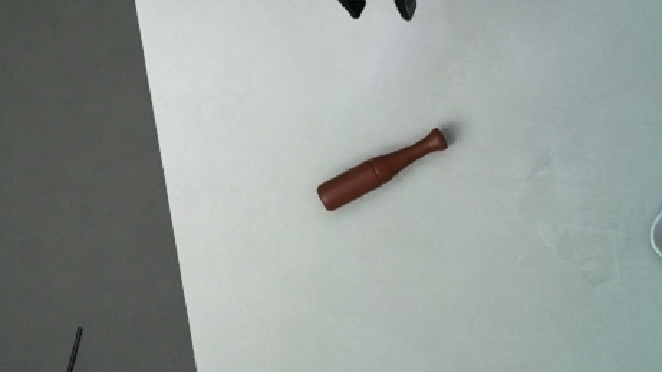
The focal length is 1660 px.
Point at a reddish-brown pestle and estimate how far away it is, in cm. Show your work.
Location: (356, 184)
Edge pixels: (320, 200), (445, 137)
Span in the image = √((445 - 320)² + (200 - 137)²) = 140 px
True span ≈ 14.5 cm
Distance from the camera = focal length · true span / span in the image = 1660 · 14.5 / 140 = 171.9 cm
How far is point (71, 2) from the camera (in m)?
2.617
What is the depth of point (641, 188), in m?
1.687
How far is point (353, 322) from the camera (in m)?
1.745
